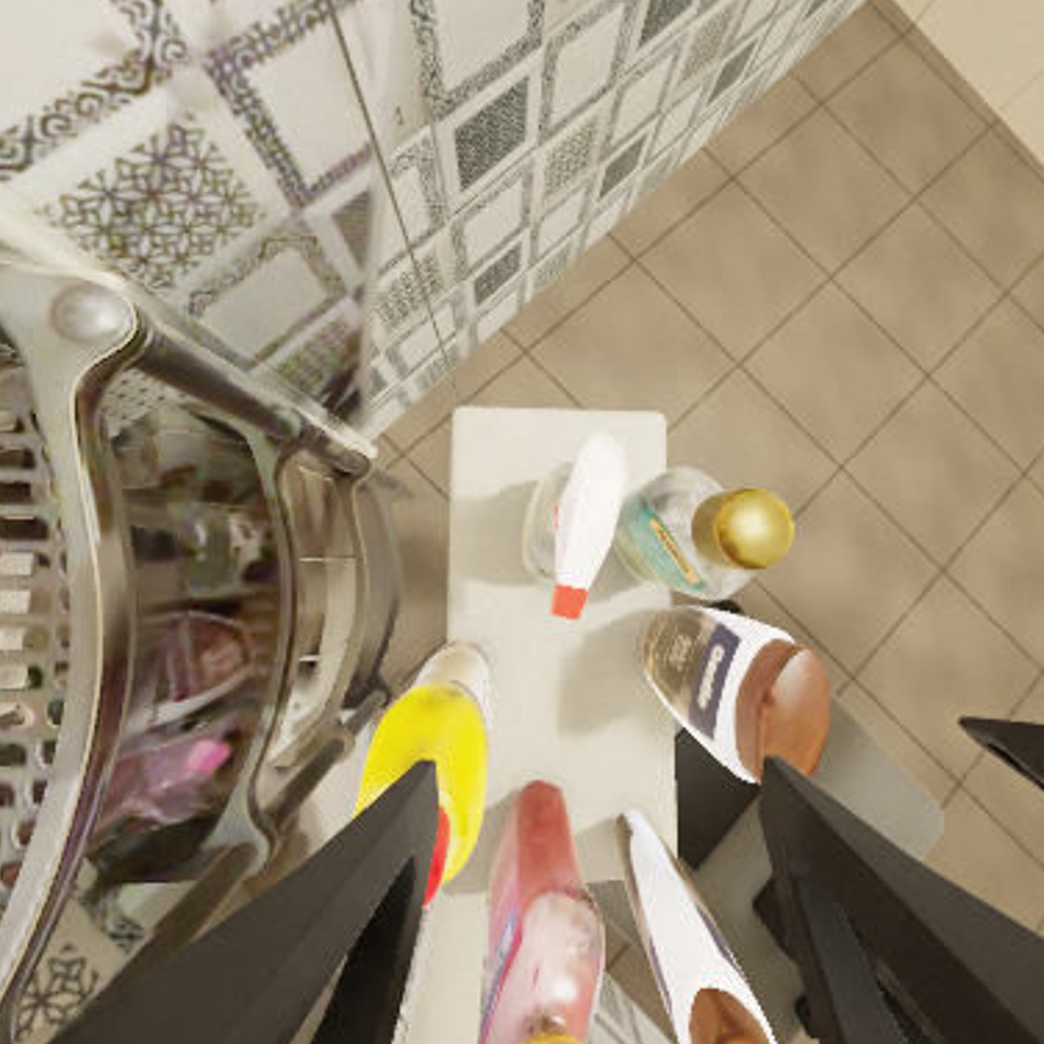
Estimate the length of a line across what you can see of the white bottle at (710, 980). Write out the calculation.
True span ~ 4.3 cm
Edges: (663, 1003), (738, 968)
Span in pixels = sqrt((738 - 663)**2 + (1003 - 968)**2) = 83 px
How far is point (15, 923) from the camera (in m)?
0.199
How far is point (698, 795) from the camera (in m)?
0.772
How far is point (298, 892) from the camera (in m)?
0.062
